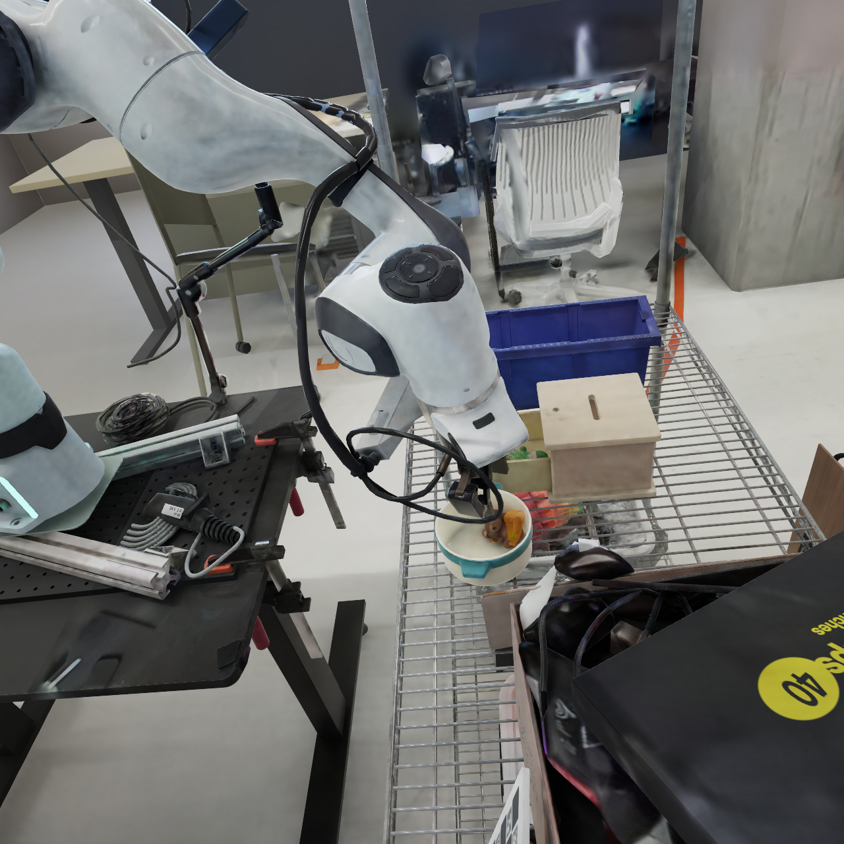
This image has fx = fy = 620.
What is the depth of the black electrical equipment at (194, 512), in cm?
87.5
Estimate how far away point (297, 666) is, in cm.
114.5
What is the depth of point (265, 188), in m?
0.97
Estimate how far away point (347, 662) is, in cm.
145.8
